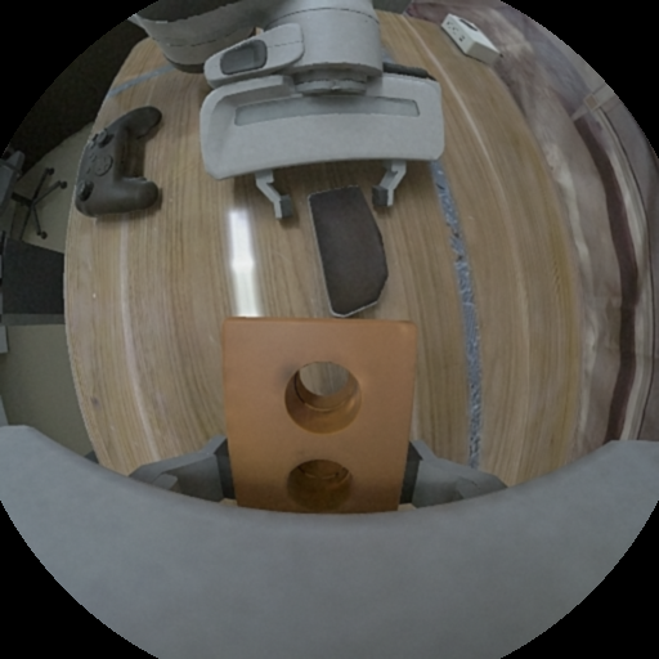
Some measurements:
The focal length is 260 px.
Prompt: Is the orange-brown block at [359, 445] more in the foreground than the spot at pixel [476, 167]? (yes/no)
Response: yes

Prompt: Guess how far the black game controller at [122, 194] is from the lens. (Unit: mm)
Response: roughly 164 mm

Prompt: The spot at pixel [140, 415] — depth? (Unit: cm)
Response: roughly 21 cm

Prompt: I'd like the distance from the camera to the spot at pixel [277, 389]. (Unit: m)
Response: roughly 0.06 m

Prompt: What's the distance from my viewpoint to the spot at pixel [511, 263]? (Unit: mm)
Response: roughly 249 mm

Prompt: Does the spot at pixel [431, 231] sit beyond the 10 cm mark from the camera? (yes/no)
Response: yes

